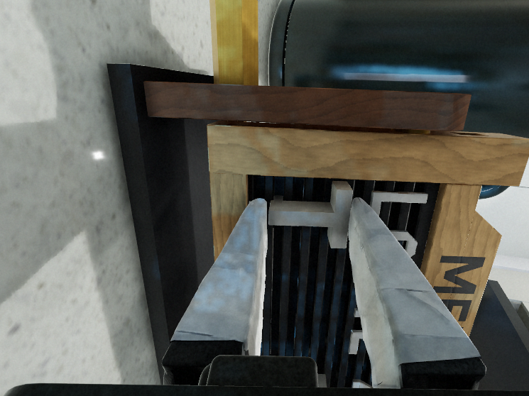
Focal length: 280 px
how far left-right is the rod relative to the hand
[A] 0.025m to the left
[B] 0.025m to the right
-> [A] 0.025m to the left
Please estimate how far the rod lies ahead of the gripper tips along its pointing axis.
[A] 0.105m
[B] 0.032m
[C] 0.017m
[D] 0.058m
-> [B] 0.032m
